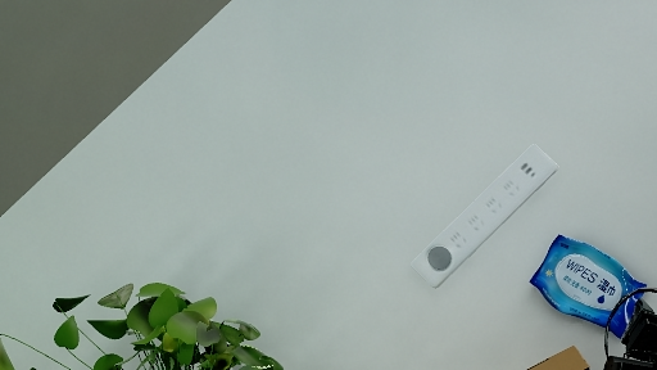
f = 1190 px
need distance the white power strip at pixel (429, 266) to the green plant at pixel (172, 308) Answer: They're about 0.45 m apart.
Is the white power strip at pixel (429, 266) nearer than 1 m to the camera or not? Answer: no
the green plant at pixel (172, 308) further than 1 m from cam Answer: yes
